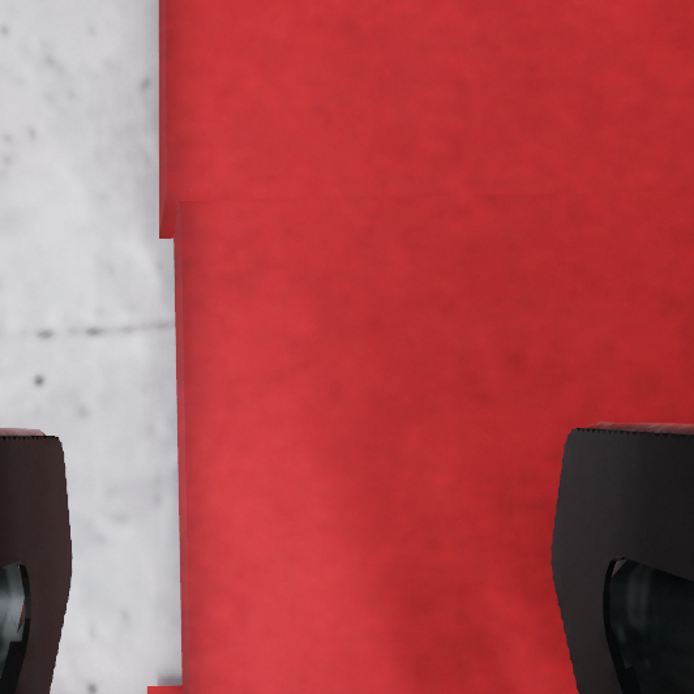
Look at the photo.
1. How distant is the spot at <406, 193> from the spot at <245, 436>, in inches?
~1.5 in
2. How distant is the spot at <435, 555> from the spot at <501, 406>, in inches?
~0.8 in
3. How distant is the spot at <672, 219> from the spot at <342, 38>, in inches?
~2.0 in
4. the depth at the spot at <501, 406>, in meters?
~0.148 m
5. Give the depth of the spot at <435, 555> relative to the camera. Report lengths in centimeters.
~14.5 cm
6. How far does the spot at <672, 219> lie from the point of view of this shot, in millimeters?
~153 mm
